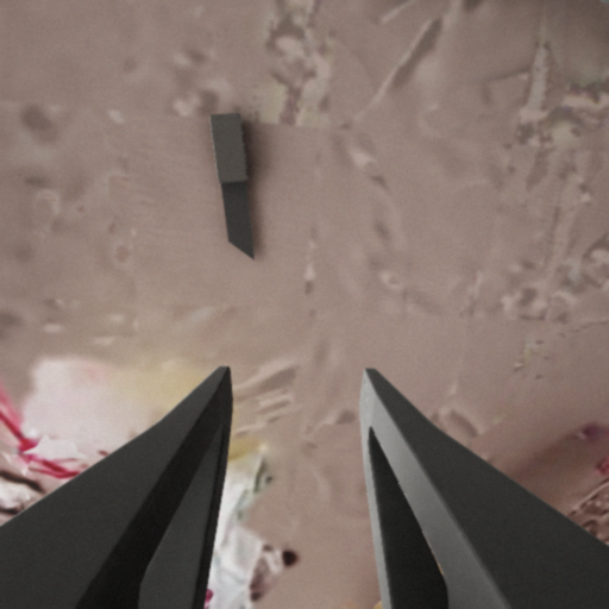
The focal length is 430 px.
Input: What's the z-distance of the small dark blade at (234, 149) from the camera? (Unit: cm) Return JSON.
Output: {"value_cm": 20.1}
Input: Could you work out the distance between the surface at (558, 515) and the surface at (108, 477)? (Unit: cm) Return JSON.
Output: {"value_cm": 5.9}
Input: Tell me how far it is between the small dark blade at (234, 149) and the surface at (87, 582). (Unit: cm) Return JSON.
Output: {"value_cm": 18.7}
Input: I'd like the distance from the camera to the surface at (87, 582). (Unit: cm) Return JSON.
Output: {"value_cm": 4.3}
